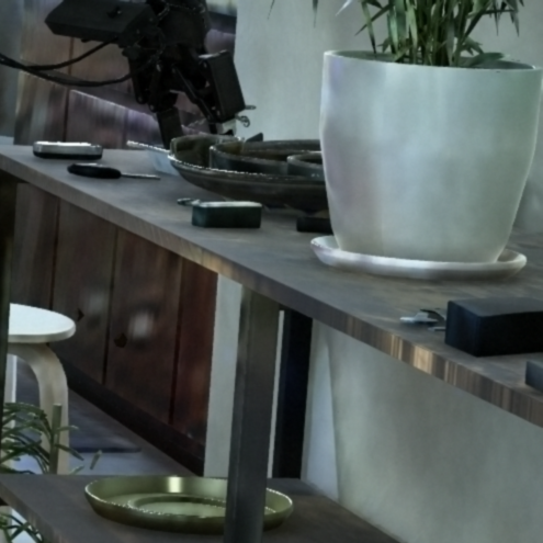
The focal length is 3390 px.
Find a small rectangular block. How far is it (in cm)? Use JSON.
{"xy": [216, 211], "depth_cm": 282.1}
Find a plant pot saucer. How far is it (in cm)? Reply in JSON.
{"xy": [335, 259], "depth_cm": 260.1}
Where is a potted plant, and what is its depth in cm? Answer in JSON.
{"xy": [454, 122], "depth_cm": 254.9}
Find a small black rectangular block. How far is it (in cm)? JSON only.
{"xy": [518, 316], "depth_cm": 220.6}
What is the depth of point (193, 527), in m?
3.217
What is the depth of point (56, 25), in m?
3.175
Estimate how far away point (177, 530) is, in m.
3.222
